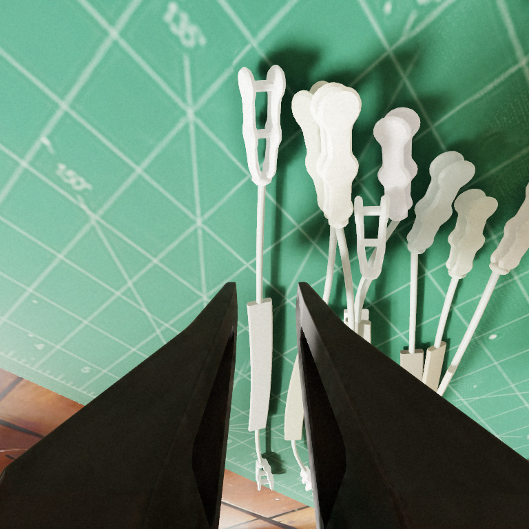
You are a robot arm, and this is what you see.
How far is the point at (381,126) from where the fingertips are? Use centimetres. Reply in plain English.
Distance from the claw tips to the point at (381,126) is estimated at 6.2cm.
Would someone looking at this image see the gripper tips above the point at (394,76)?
No.
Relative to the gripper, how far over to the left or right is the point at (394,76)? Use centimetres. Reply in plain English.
The left-right offset of the point at (394,76) with respect to the end effector is 3.5cm right.
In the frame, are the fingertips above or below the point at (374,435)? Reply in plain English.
The fingertips appear above the point at (374,435) in the frame.
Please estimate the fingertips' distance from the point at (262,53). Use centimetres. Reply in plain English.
Distance from the fingertips to the point at (262,53): 7.1cm.
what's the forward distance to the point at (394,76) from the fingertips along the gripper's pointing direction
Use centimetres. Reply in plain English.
Along the gripper's pointing direction, the point at (394,76) lies ahead of the fingertips by 2.0cm.
